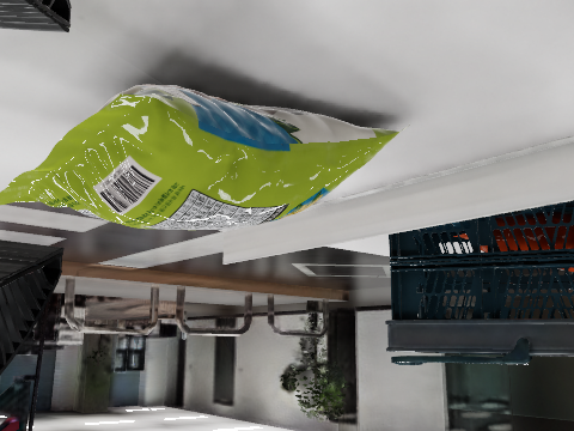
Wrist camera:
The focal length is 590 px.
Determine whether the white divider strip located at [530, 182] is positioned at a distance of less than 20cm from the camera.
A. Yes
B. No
B
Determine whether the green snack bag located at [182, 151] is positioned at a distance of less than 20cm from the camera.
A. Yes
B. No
B
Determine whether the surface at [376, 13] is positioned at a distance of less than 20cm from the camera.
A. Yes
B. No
B
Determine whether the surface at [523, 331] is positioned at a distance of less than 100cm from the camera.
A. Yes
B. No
A
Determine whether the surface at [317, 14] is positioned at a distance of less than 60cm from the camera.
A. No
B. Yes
B
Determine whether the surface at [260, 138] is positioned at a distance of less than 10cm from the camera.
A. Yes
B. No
B
